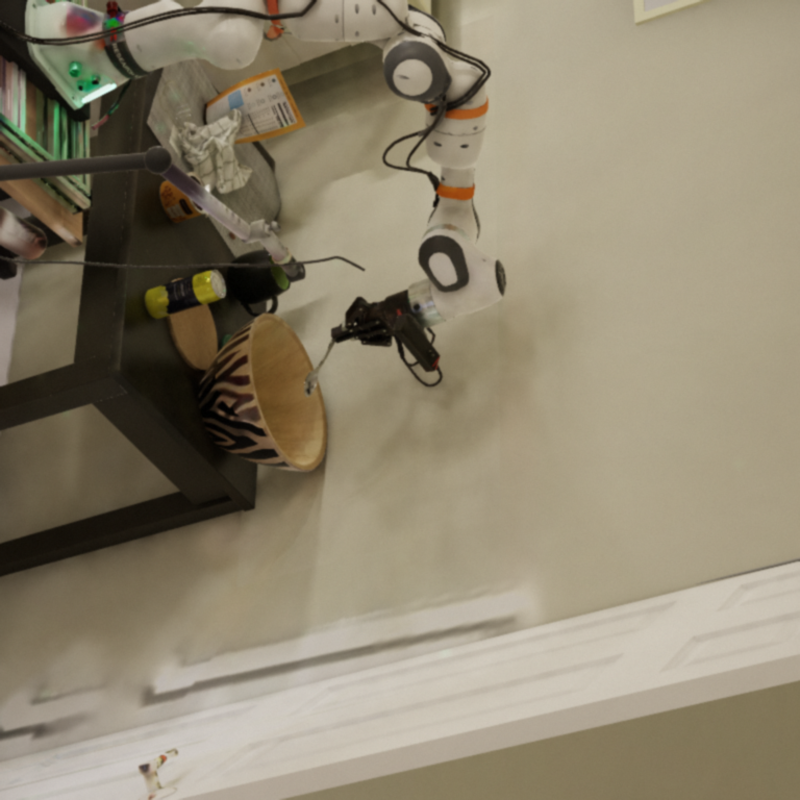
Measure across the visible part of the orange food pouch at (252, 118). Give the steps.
Physical span ≈ 12.6 cm
Edge pixels: (239, 82), (260, 140)
Span in pixels = √((260 - 239)² + (140 - 82)²) = 62 px
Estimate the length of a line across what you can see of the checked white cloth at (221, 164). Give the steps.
Physical span ≈ 14.3 cm
Edge pixels: (208, 124), (230, 191)
Span in pixels = √((230 - 208)² + (191 - 124)²) = 71 px
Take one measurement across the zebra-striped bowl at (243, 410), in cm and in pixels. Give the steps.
Physical span ≈ 27.1 cm
Edge pixels: (237, 331), (283, 469)
Span in pixels = √((283 - 237)² + (469 - 331)²) = 145 px
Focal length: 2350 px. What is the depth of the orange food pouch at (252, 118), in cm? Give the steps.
Depth = focal length × physical span / span in pixels = 2350 × 12.6 / 62 = 477.6 cm
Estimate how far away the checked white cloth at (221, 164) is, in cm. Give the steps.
Depth = focal length × physical span / span in pixels = 2350 × 14.3 / 71 = 473.3 cm
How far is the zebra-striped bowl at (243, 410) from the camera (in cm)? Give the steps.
Depth = focal length × physical span / span in pixels = 2350 × 27.1 / 145 = 439.2 cm
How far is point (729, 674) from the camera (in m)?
3.211
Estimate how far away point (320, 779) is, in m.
3.453
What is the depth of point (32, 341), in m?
5.136
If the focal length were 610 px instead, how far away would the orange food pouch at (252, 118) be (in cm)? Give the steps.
Depth = focal length × physical span / span in pixels = 610 × 12.6 / 62 = 124.0 cm
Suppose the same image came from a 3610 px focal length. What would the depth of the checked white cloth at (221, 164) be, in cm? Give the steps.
Depth = focal length × physical span / span in pixels = 3610 × 14.3 / 71 = 727.1 cm
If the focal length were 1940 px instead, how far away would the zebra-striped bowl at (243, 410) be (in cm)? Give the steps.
Depth = focal length × physical span / span in pixels = 1940 × 27.1 / 145 = 362.6 cm
